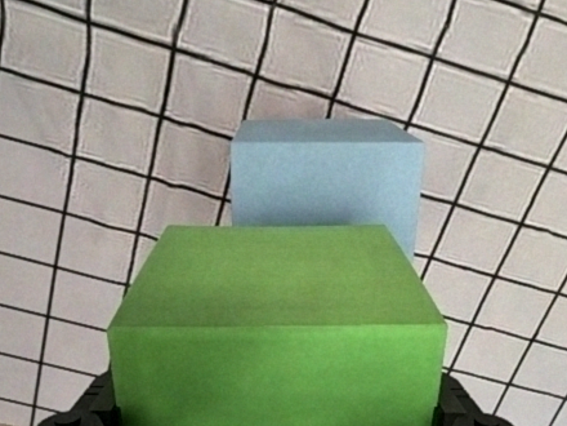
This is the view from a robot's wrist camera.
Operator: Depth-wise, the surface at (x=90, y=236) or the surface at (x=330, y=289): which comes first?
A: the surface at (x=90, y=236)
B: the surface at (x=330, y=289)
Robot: B
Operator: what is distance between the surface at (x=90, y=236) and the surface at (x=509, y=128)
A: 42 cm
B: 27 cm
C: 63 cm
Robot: B
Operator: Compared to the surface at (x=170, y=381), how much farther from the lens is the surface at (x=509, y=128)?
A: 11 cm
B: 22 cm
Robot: B
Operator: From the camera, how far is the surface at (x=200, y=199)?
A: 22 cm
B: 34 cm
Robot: B
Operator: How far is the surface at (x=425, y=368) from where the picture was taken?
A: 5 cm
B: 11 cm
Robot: B
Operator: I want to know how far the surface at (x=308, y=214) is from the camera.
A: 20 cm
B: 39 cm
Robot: A
